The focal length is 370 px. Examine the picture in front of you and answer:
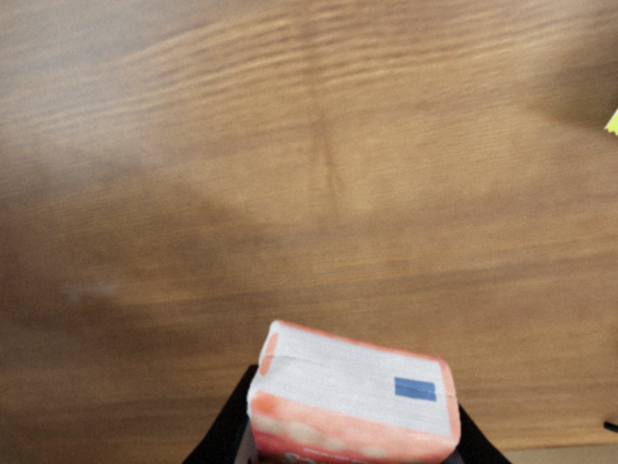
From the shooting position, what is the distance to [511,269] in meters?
0.200

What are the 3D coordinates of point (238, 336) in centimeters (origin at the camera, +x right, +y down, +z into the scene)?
(-4.9, 7.3, 25.8)

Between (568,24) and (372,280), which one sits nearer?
(568,24)

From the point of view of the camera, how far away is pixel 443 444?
0.273 ft

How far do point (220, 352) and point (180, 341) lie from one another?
0.029 m

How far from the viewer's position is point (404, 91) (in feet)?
0.484

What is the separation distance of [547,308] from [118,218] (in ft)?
0.833

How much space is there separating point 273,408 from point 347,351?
0.024m

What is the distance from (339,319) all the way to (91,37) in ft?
0.634

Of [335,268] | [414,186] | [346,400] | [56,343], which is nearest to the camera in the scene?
[346,400]

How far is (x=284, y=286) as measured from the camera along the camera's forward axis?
0.224m

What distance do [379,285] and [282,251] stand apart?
6.1 centimetres

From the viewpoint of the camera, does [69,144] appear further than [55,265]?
No

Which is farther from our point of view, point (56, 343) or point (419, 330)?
point (56, 343)

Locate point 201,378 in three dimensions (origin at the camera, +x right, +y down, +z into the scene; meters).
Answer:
(-0.085, 0.116, 0.295)

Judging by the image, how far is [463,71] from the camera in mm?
141

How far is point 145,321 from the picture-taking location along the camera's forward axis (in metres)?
0.255

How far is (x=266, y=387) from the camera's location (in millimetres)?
86

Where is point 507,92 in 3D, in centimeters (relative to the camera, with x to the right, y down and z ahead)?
(8.0, -5.7, 14.4)

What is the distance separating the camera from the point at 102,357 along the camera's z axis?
28.7cm

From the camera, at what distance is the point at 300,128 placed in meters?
0.161

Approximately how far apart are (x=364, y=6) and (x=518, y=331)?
212mm

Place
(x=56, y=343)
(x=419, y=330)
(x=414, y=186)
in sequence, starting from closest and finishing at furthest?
(x=414, y=186), (x=419, y=330), (x=56, y=343)
